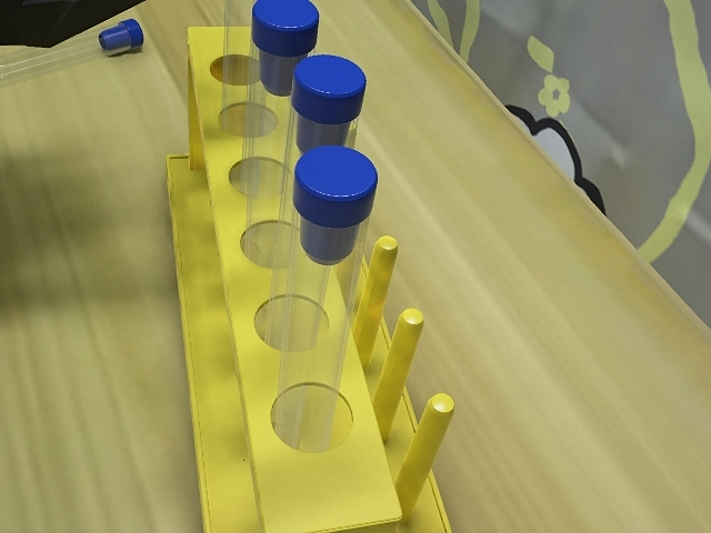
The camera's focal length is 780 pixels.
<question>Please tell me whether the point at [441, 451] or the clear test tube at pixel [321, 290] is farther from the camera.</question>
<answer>point at [441, 451]</answer>
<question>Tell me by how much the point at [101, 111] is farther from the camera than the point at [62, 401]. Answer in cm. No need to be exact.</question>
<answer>12</answer>
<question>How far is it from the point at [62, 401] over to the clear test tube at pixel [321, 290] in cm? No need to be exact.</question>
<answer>18</answer>
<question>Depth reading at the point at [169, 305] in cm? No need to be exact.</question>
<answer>33</answer>
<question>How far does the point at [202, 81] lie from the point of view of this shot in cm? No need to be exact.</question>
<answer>30</answer>
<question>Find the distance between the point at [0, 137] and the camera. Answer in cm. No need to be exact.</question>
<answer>39</answer>
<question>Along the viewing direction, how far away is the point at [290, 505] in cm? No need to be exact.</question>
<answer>19</answer>
